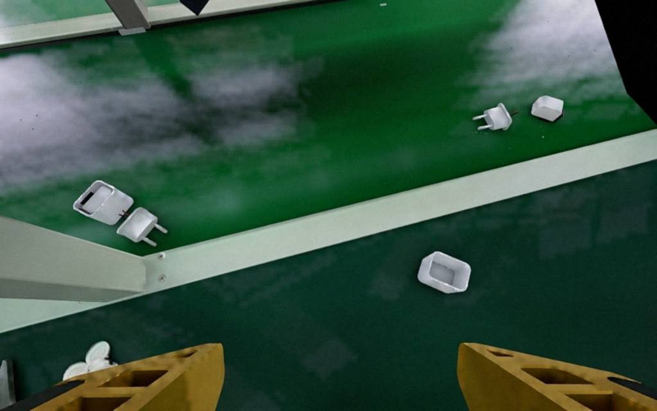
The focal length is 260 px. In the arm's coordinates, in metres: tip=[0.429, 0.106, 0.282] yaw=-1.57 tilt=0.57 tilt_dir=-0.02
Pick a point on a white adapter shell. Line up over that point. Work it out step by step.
White adapter shell: pixel (449, 268)
Where the gripper would land: (329, 325)
Gap right in the picture ≈ 0.131 m
Gap up in the picture ≈ 0.057 m
Picture right, in the arm's axes = (cos(yaw), sin(yaw)) = (cos(-1.57), sin(-1.57)) = (0.001, -1.000)
Picture up, in the arm's axes = (-sin(yaw), cos(yaw)) = (1.000, 0.001)
Move = gap right * picture right + gap up * picture up = 0.131 * (0.001, -1.000) + 0.057 * (1.000, 0.001) = (0.057, -0.131) m
Goal = tip + move = (0.429, 0.106) + (0.057, -0.131) = (0.486, -0.025) m
Length of the move = sqrt(0.057^2 + (-0.131)^2) = 0.143 m
Lined up already (within 0.02 m)? 0.143 >= 0.02, so no
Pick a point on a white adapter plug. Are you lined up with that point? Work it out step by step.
White adapter plug: pixel (495, 115)
Where the gripper would land: (329, 325)
Gap right in the picture ≈ 0.230 m
Gap up in the picture ≈ 0.266 m
Picture right, in the arm's axes = (cos(yaw), sin(yaw)) = (cos(-1.57), sin(-1.57)) = (0.001, -1.000)
Picture up, in the arm's axes = (-sin(yaw), cos(yaw)) = (1.000, 0.001)
Move = gap right * picture right + gap up * picture up = 0.230 * (0.001, -1.000) + 0.266 * (1.000, 0.001) = (0.266, -0.230) m
Goal = tip + move = (0.429, 0.106) + (0.266, -0.230) = (0.695, -0.124) m
Length of the move = sqrt(0.266^2 + (-0.230)^2) = 0.352 m
Lined up (within 0.02 m)? 0.352 >= 0.02, so no
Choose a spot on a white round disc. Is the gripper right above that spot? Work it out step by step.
White round disc: pixel (100, 351)
Where the gripper would land: (329, 325)
Gap right in the picture ≈ -0.220 m
Gap up in the picture ≈ -0.024 m
Picture right, in the arm's axes = (cos(yaw), sin(yaw)) = (cos(-1.57), sin(-1.57)) = (0.001, -1.000)
Picture up, in the arm's axes = (-sin(yaw), cos(yaw)) = (1.000, 0.001)
Move = gap right * picture right + gap up * picture up = -0.220 * (0.001, -1.000) + (-0.024) * (1.000, 0.001) = (-0.024, 0.220) m
Goal = tip + move = (0.429, 0.106) + (-0.024, 0.220) = (0.405, 0.326) m
Length of the move = sqrt((-0.024)^2 + 0.220^2) = 0.221 m
Lined up (within 0.02 m)? 0.221 >= 0.02, so no
